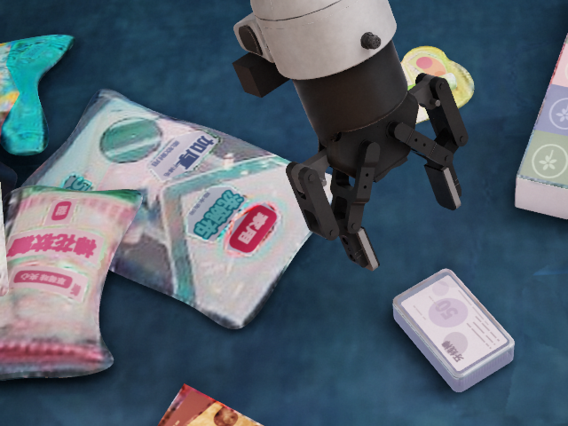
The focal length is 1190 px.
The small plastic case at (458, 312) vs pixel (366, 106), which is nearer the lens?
pixel (366, 106)
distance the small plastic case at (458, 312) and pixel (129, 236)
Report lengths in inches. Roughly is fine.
12
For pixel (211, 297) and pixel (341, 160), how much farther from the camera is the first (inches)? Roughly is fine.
6
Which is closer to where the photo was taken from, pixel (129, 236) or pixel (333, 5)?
pixel (333, 5)
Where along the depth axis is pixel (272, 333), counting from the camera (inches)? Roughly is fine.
38
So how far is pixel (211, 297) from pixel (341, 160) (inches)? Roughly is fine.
8
